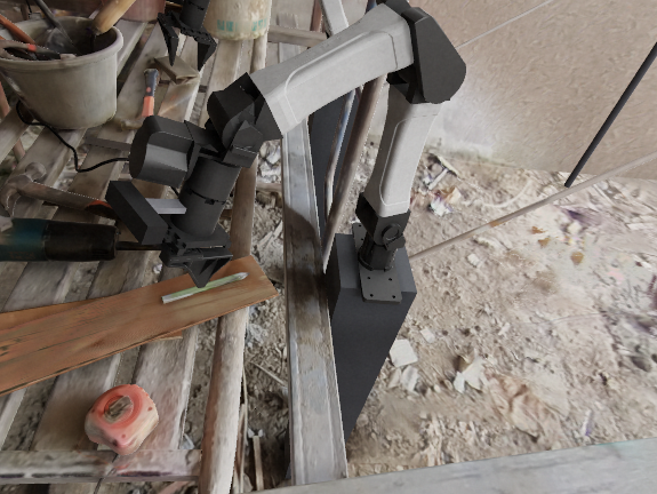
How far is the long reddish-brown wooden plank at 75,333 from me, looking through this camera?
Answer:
Somewhere near 25 in.
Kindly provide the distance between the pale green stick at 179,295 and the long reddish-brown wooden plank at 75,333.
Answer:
About 6 in, straight-line.
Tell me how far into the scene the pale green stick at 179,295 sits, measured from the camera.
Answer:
28 in, roughly.
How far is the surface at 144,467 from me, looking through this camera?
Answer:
Looks like 21 in.
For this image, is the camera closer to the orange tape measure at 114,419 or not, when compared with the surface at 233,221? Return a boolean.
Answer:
true
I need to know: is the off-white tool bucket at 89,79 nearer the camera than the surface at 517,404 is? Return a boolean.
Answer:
true
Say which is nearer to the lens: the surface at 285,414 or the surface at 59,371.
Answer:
That's the surface at 59,371.
